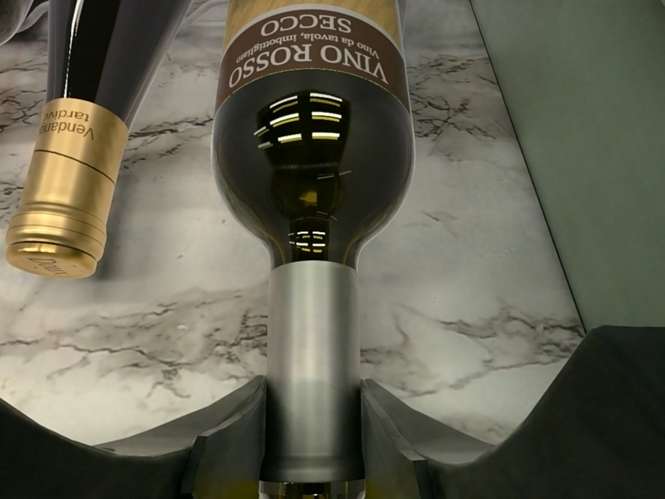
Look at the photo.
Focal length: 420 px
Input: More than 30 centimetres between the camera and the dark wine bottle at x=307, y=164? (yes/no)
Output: No
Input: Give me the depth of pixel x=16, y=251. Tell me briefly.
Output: It's about 14 centimetres away.
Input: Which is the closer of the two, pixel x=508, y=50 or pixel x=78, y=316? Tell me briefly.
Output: It looks like pixel x=78, y=316 is nearer.
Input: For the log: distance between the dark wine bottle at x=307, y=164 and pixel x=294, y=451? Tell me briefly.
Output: I'd say 8 centimetres.
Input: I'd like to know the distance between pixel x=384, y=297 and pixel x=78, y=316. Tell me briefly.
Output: My estimate is 12 centimetres.
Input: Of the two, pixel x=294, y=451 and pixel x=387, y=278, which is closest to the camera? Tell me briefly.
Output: Pixel x=294, y=451 is nearer.
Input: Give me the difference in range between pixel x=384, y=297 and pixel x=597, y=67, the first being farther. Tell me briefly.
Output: It's 4 centimetres farther away.
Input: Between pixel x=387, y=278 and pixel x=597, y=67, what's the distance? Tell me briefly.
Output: 10 centimetres
